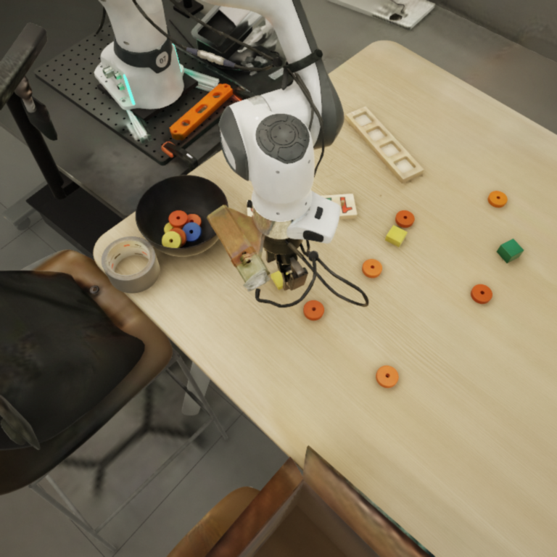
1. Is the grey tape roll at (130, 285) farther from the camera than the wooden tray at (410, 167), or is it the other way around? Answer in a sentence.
That's the wooden tray.
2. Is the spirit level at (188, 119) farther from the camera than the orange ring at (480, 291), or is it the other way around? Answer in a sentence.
That's the spirit level.
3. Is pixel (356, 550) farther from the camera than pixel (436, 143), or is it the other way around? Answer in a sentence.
That's pixel (436, 143).
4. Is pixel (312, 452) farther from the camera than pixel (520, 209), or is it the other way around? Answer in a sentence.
That's pixel (520, 209).
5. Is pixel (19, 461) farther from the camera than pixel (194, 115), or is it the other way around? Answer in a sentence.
That's pixel (194, 115).
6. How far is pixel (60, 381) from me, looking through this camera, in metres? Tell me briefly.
Roughly 1.033 m from the viewpoint.
